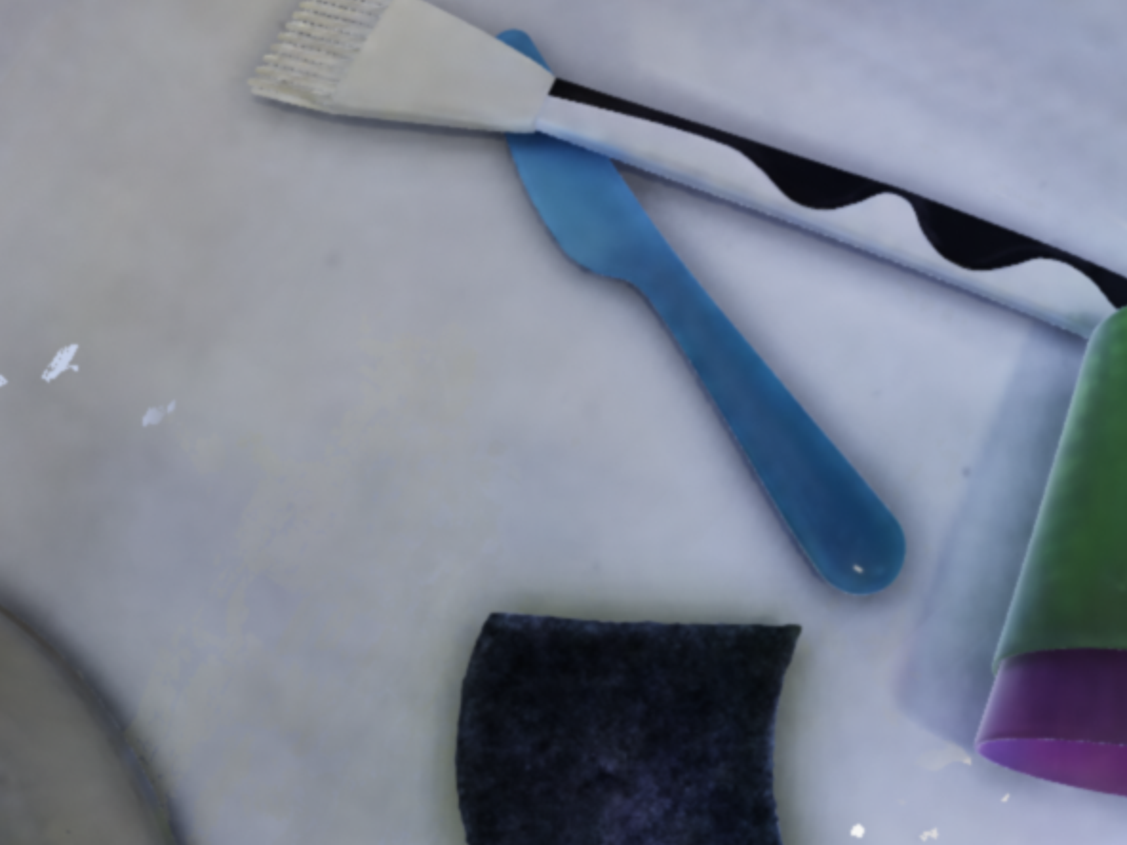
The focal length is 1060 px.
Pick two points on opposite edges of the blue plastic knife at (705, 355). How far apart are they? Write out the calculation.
Real size ≈ 14.3 cm
Endpoints: (528, 133), (888, 584)
Size in the image = √((888 − 528)² + (584 − 133)²) = 577 px
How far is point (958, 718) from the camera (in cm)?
23.3
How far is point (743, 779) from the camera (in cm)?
21.2
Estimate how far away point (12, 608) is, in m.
0.232
